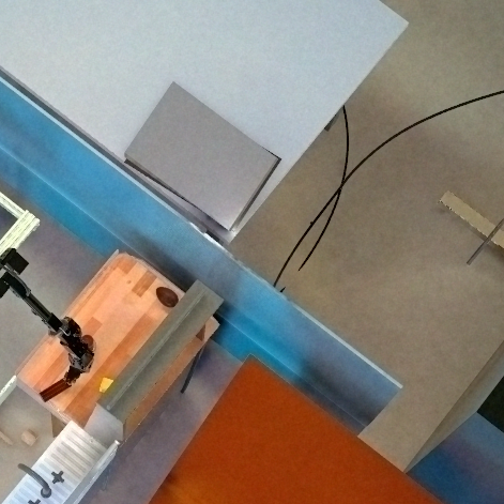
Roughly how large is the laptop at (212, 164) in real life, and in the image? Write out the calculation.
Actual span ≈ 30.9 cm
Endpoints: (146, 120), (257, 194)
Apparent span = √((257 − 146)² + (194 − 120)²) = 133 px
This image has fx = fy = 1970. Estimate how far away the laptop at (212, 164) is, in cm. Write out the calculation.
Distance = focal length × actual span / apparent span = 1970 × 30.9 / 133 = 457.7 cm
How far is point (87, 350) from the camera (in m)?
4.328
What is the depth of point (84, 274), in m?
5.201
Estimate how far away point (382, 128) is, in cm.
534.5
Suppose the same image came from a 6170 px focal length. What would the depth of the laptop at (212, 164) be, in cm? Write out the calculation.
Distance = focal length × actual span / apparent span = 6170 × 30.9 / 133 = 1433.5 cm
